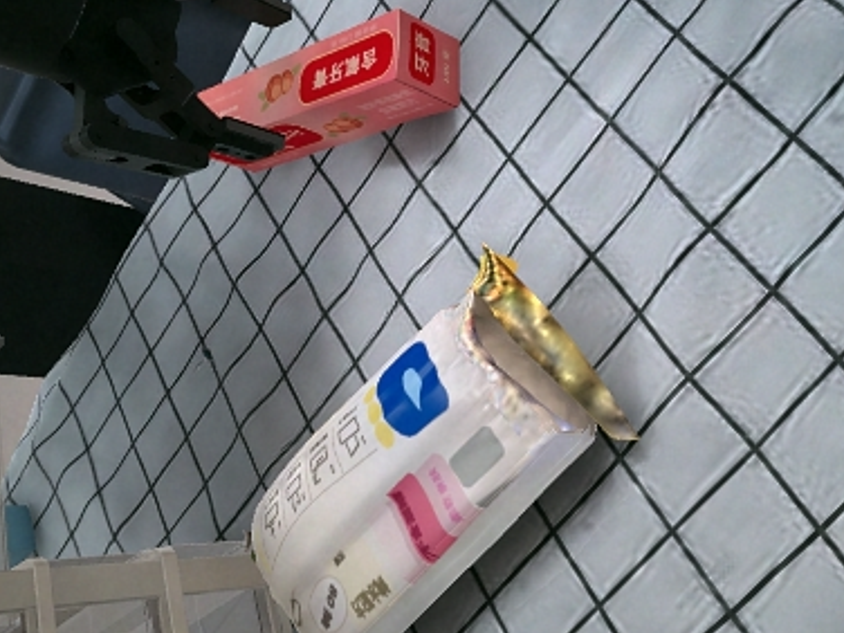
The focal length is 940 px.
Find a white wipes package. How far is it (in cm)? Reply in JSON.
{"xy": [483, 373], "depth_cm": 37.7}
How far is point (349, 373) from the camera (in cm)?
50.8
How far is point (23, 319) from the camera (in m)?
0.908
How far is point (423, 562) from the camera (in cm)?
39.3
